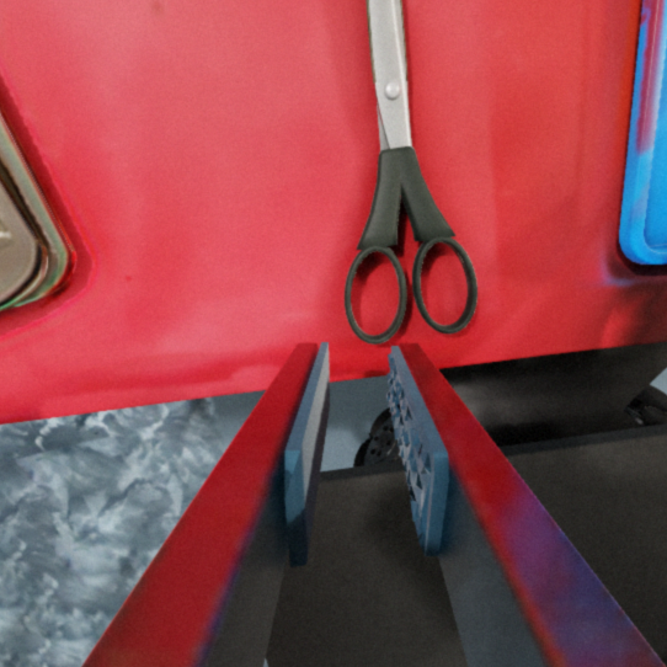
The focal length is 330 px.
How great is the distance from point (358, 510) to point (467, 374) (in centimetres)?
19.4

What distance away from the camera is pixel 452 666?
218 millimetres

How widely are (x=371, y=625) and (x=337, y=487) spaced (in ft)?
0.382

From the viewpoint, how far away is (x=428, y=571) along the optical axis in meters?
0.198

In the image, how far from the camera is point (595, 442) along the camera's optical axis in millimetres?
172

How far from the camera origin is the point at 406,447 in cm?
6.1

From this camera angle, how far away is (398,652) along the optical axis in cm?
21.7

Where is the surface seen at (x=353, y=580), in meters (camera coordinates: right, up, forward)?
(0.017, -0.162, 0.203)

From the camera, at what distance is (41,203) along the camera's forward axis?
12.4 centimetres

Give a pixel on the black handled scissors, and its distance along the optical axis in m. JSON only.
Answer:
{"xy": [383, 228], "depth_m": 0.115}

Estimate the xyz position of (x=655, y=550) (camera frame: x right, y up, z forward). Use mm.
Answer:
(215, -143, 185)

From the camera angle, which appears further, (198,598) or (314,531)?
(314,531)

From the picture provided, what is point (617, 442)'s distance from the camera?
0.556ft

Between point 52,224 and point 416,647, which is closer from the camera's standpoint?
point 52,224

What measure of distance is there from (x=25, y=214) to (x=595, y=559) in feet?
1.116

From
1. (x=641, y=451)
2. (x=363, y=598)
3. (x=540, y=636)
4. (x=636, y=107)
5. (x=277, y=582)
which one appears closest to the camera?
(x=540, y=636)

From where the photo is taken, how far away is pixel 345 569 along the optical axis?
7.92 inches
